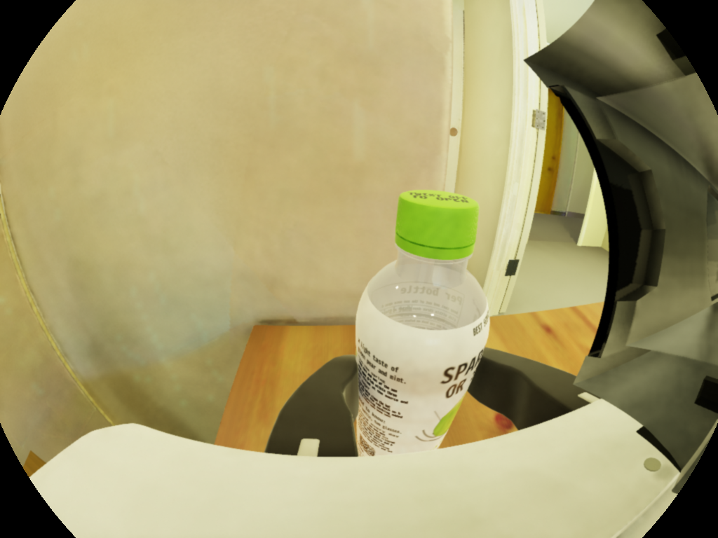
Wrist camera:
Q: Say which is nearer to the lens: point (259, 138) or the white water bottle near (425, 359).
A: Of point (259, 138) and the white water bottle near (425, 359), nearest the camera position is the white water bottle near (425, 359).
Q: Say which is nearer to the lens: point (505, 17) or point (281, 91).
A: Of point (505, 17) and point (281, 91), nearest the camera position is point (281, 91).
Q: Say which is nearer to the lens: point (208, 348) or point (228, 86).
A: Of point (208, 348) and point (228, 86), nearest the camera position is point (228, 86).
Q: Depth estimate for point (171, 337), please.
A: From where the picture was taken, point (171, 337) is about 0.408 m away.
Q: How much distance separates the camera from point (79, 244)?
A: Relative to the camera, point (79, 244) sits at a depth of 0.297 m.
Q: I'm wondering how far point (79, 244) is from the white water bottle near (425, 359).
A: The vector from the white water bottle near (425, 359) to point (79, 244) has a length of 0.573 m.
